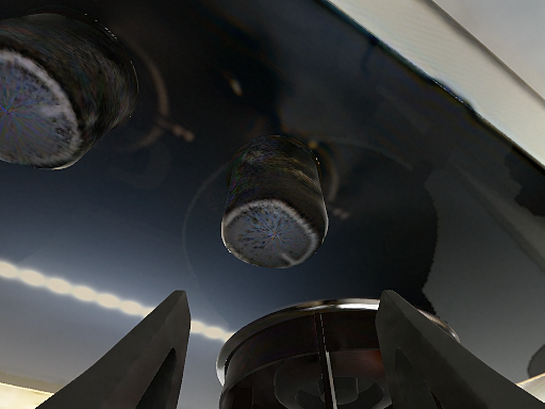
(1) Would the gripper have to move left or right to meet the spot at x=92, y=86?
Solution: left
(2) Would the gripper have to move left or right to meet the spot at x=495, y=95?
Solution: right
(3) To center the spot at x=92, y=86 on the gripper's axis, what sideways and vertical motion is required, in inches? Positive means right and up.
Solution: [-2, 2]
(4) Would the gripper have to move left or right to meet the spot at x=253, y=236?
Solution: left
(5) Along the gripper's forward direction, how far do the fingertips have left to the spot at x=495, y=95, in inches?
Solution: 3
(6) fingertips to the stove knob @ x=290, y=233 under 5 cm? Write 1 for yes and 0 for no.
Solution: 1
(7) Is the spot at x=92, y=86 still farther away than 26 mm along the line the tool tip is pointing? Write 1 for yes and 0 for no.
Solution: 1
